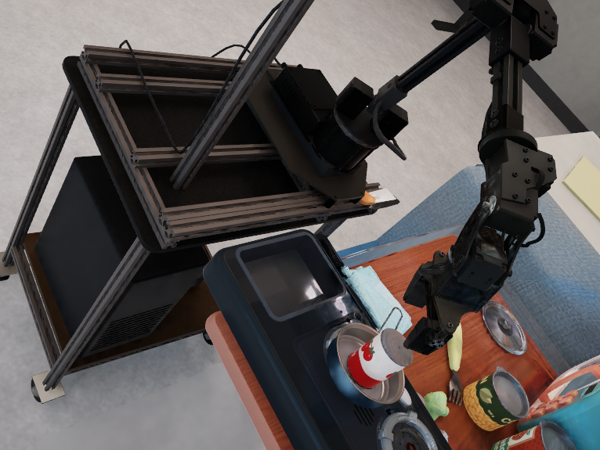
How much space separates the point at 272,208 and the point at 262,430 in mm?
325

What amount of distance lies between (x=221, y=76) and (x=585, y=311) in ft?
2.551

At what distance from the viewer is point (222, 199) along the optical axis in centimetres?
83.0

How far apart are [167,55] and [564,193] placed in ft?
3.378

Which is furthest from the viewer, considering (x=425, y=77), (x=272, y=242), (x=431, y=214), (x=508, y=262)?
(x=431, y=214)

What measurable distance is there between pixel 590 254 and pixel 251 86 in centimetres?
75.0

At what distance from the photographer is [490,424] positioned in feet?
2.575

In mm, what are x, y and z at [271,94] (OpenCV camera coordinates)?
(-49, -221, 936)

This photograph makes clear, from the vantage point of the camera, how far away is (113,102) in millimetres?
792

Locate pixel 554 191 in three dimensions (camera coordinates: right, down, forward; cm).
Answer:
(61.2, -8.2, 138.8)

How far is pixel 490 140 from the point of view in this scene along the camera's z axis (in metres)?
0.514

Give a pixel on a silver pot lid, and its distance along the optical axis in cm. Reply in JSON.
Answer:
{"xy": [500, 323], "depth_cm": 96.7}

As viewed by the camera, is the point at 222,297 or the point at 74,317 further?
the point at 74,317

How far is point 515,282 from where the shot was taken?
1.085 m

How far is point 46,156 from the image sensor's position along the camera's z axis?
0.943 metres

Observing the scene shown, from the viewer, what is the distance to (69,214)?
0.990 m

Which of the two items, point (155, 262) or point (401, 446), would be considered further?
point (155, 262)

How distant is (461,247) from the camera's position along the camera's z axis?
49.7 cm
